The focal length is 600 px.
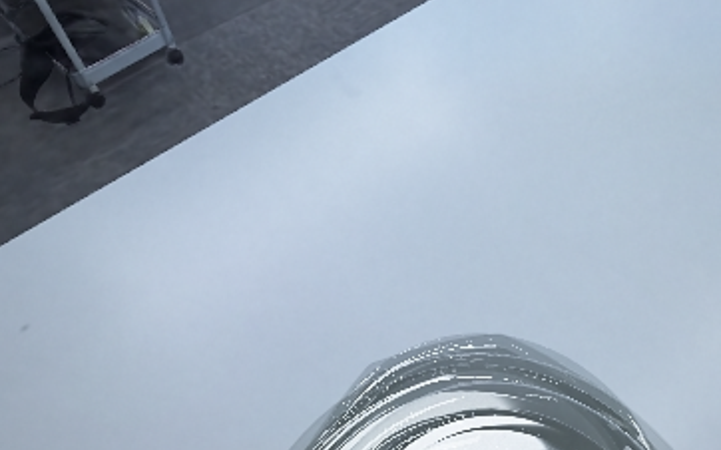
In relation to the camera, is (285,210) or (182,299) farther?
(285,210)

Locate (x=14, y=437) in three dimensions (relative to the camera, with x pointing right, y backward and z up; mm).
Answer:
(-165, -324, -102)

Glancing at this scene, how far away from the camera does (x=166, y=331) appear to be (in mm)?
348

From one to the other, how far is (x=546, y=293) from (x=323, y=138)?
7.33 inches

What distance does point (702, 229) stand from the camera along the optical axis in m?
0.35

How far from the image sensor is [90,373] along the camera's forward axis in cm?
33.9

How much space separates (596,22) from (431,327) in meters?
0.31

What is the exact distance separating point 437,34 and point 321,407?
0.31 metres

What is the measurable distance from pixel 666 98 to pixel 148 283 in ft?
1.22

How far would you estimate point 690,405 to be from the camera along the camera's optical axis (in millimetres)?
291

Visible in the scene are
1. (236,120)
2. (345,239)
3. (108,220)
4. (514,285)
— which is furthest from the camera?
(236,120)

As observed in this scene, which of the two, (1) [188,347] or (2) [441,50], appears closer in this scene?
(1) [188,347]

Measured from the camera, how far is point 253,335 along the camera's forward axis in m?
0.34

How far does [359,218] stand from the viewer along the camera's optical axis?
1.244ft

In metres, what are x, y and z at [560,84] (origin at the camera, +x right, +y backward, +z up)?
(0.152, -0.433, 0.106)

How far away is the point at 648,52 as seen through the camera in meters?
0.45

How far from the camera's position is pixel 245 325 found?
345 mm

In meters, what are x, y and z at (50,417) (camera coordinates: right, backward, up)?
(-0.151, -0.327, -0.094)

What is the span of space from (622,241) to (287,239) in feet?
0.67

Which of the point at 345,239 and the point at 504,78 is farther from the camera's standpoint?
the point at 504,78

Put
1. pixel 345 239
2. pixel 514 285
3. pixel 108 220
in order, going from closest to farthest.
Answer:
pixel 514 285, pixel 345 239, pixel 108 220

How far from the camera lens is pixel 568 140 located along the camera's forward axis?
0.40 metres

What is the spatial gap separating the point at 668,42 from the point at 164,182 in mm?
394
